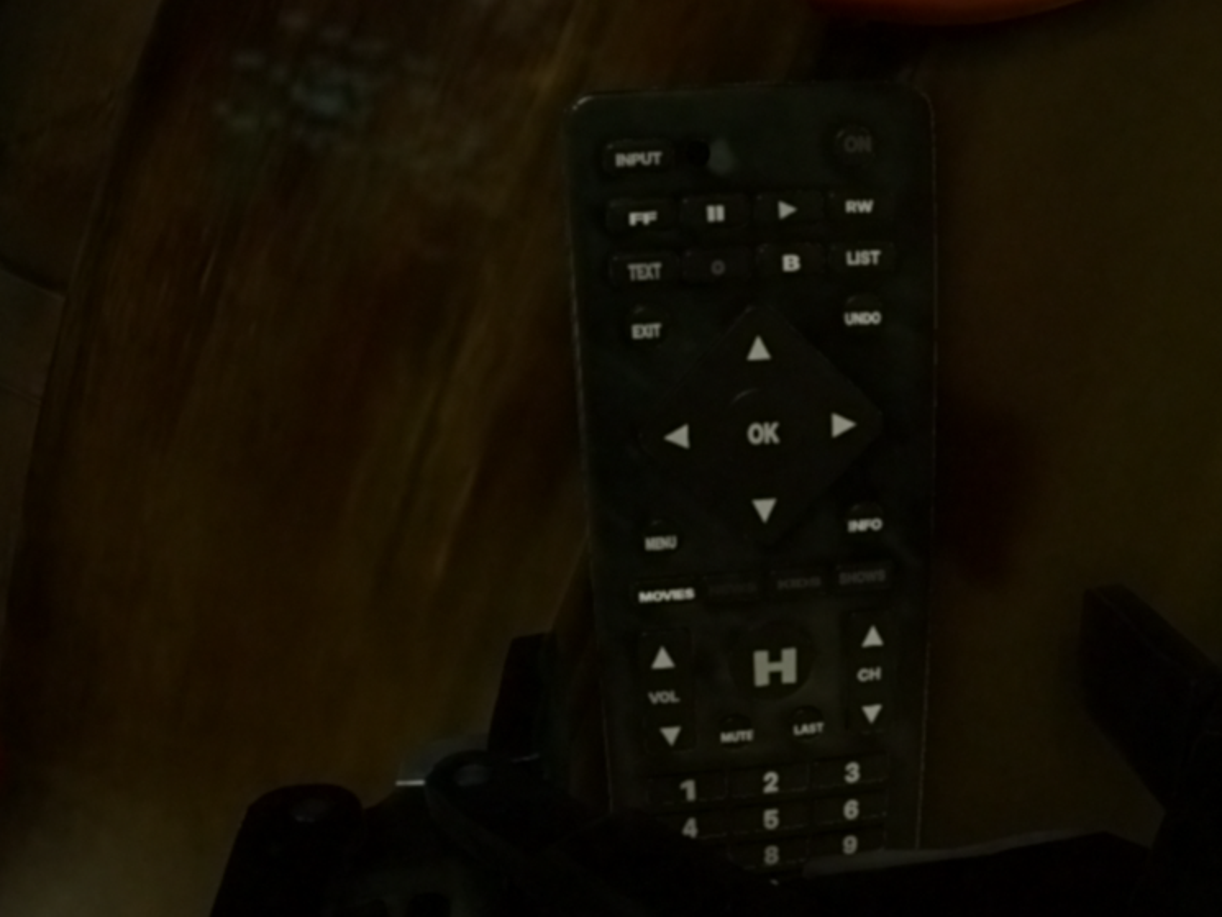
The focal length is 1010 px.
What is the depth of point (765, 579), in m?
0.15
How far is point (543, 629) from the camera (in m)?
0.19
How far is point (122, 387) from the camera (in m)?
0.33
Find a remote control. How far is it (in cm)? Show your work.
Location: (742, 404)
Edge pixels: (583, 490), (933, 476)
Apparent size = √((933 − 583)² + (490 − 476)²) = 350 px
True size ≈ 5.3 cm
Depth = focal length × true size / apparent size = 1010 × 5.3 / 350 = 15.3 cm
